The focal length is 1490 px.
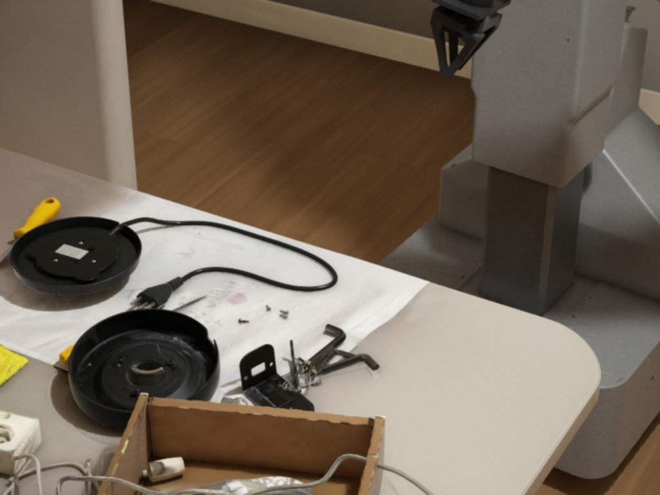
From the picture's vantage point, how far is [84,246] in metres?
1.686

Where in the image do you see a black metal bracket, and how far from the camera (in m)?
(263, 396), 1.498 m

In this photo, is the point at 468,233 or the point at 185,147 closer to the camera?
the point at 468,233

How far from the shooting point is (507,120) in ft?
7.552

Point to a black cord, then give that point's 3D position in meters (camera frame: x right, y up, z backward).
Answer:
[291,248], at (-0.045, -0.001, -1.731)

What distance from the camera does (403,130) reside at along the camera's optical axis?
11.564 feet

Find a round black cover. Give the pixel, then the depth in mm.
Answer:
(164,345), 1545 mm

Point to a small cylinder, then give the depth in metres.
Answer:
(169, 468), 1.388 metres

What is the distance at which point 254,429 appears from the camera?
4.563 ft

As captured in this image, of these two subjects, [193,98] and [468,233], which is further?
[193,98]

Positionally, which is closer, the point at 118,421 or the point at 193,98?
the point at 118,421

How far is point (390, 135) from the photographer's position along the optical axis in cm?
350.3

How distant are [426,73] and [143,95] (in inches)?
28.22

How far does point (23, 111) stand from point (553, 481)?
1.061 metres

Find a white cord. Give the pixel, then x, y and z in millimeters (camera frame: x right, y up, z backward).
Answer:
(33,457), at (-274, -195, -1375)

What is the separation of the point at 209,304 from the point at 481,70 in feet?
2.669

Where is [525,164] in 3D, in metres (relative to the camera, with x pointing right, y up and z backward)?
(0.305, 0.130, -2.320)

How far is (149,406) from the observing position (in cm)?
139.3

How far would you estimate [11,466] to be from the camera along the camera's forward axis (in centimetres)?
139.8

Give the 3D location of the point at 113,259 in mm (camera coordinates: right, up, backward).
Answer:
(-242, -13, -1664)

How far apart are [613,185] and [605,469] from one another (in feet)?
1.540

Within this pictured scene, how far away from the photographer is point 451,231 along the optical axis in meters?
2.688
